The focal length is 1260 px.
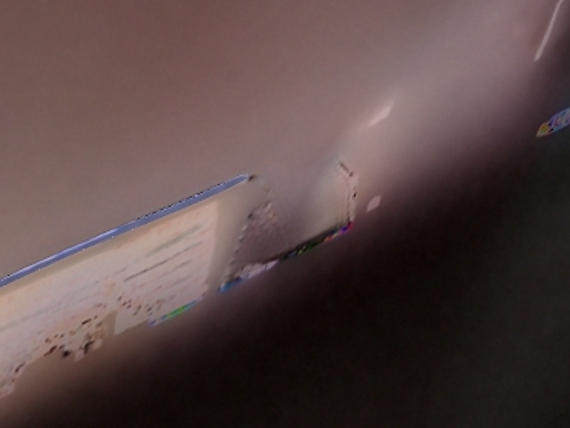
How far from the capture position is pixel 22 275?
1.806ft

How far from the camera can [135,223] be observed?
1.938 feet

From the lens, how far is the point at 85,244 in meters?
0.571

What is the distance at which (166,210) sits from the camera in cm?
60.3
